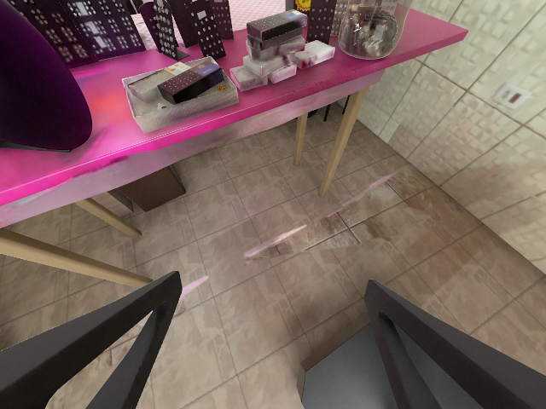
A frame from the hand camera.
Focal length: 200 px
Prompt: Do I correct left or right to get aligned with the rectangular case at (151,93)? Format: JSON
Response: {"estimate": "left"}

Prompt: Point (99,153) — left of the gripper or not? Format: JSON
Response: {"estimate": true}

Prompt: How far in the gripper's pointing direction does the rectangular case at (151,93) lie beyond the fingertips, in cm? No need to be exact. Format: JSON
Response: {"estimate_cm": 32}

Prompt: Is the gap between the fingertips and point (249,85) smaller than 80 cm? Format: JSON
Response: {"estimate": true}

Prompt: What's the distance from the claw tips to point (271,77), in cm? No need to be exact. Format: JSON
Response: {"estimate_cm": 44}

